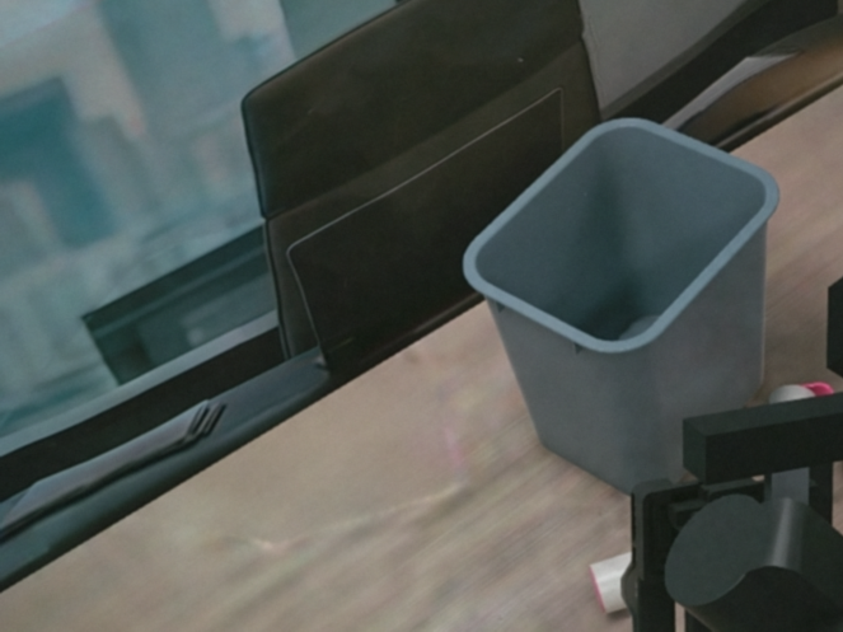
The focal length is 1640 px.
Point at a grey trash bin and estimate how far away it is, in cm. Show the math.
Location: (635, 249)
Edges: (529, 414), (748, 162)
Size in pixels = √((748 - 529)² + (414 - 162)²) = 334 px
Physical size ≈ 30.1 cm
Depth = focal length · physical size / size in pixels = 1640 · 30.1 / 334 = 147.8 cm
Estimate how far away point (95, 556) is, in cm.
155.1
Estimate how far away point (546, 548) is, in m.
1.469
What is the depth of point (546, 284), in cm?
149.4
